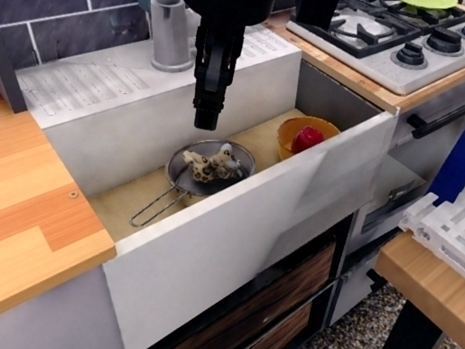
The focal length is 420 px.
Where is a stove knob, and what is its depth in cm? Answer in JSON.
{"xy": [407, 53], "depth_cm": 52.9}
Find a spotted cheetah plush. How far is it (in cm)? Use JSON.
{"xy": [223, 165], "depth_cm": 46.1}
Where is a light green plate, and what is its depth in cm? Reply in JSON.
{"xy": [428, 4], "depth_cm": 64.2}
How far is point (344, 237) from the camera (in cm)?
64.1
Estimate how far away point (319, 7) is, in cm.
30.8
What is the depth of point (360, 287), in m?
0.81
